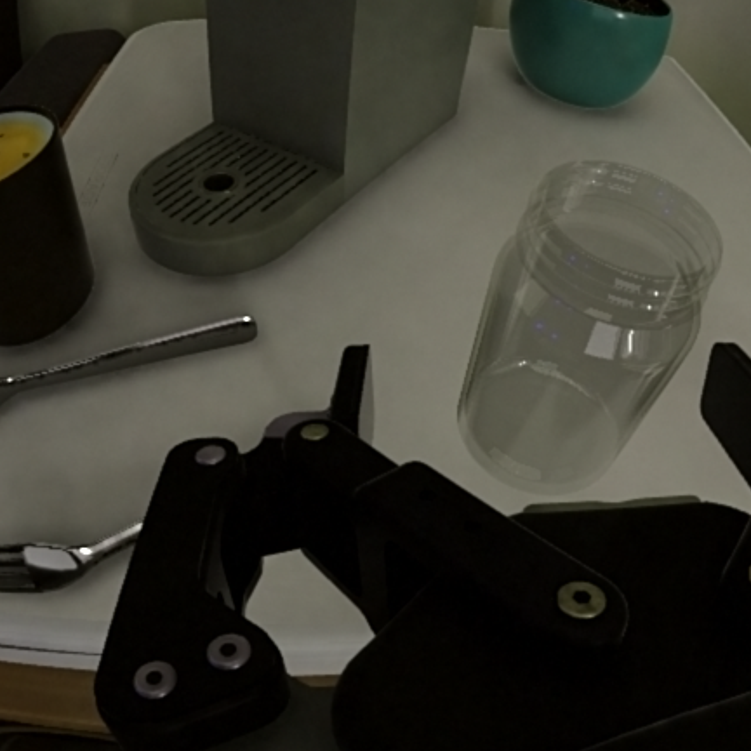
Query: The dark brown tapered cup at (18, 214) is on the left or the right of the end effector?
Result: left
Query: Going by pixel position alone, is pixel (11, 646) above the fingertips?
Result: no
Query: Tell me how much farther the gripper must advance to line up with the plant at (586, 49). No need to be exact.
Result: 36cm
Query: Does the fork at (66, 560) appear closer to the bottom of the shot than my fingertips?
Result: yes
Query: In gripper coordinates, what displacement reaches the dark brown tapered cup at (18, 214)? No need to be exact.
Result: 21cm left, 3cm up and 9cm forward
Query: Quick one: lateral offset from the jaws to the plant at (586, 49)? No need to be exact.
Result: 10cm right
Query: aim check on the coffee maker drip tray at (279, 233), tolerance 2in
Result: no
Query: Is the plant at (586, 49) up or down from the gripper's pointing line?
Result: up
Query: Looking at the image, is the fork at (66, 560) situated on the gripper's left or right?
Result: left
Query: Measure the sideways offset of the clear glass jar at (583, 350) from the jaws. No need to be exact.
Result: 2cm right
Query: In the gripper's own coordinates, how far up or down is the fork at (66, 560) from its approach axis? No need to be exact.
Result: 9cm down
